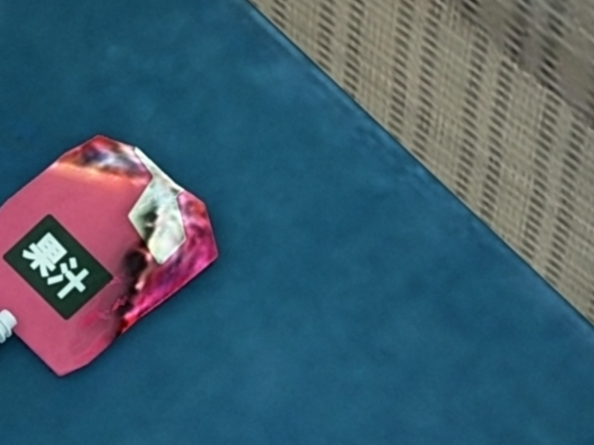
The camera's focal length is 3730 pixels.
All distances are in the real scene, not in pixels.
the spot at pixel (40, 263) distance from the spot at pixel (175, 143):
11 centimetres
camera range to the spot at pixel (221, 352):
190 centimetres
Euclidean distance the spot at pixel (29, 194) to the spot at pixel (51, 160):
3 centimetres
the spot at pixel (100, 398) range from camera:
189 centimetres
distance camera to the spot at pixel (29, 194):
194 centimetres
